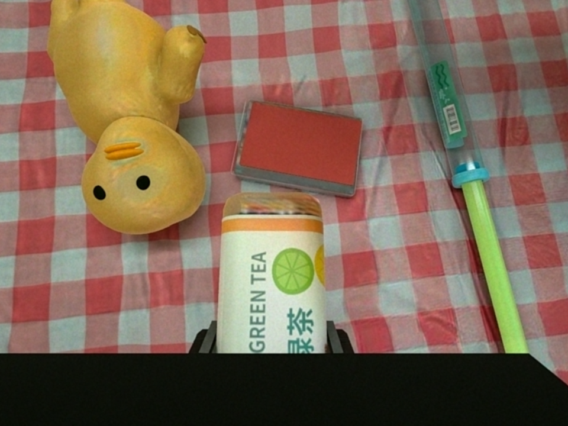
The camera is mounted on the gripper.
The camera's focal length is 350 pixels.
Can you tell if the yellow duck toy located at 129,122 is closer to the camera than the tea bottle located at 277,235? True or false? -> false
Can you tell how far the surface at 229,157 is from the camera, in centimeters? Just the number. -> 35.8
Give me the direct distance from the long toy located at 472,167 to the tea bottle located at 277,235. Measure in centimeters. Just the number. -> 23.3
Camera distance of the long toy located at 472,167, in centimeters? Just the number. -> 32.9
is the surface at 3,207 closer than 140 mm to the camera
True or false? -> false
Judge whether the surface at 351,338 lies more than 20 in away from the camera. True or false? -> false
